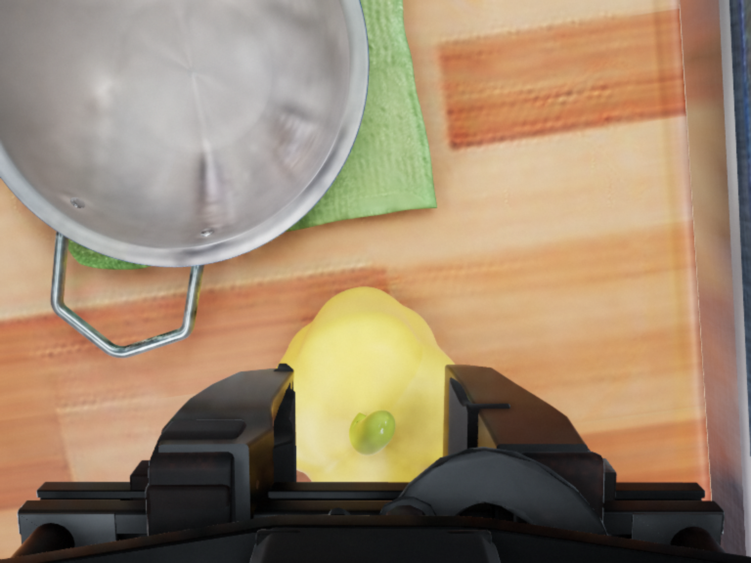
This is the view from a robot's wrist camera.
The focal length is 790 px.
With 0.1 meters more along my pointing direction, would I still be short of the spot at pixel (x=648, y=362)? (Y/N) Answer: N
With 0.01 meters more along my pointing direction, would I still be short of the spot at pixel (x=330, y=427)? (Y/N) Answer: Y
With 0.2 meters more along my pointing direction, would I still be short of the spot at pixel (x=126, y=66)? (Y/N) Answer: N
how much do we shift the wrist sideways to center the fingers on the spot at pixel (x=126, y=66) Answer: Best guess: 0.067 meters to the left.
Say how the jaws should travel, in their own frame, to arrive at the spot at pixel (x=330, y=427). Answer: Move the gripper 0.009 meters to the left, 0.011 meters down and 0.026 meters forward.
